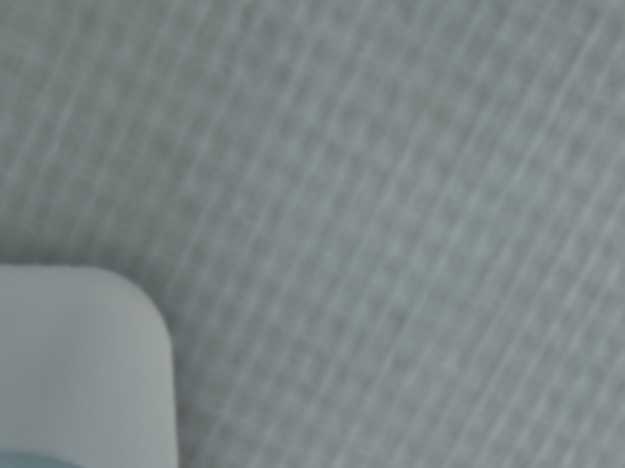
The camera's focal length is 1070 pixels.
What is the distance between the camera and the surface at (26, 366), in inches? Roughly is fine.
approx. 8 inches
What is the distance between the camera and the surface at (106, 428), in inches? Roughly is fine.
approx. 7 inches
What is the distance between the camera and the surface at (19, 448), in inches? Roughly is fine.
approx. 6 inches
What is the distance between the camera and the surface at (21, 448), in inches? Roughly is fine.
approx. 6 inches
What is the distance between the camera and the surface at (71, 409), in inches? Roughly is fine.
approx. 7 inches
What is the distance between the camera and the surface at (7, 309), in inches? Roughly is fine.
approx. 10 inches
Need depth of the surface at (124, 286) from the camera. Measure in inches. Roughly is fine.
approx. 12 inches
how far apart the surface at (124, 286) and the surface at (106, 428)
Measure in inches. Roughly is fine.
approx. 5 inches
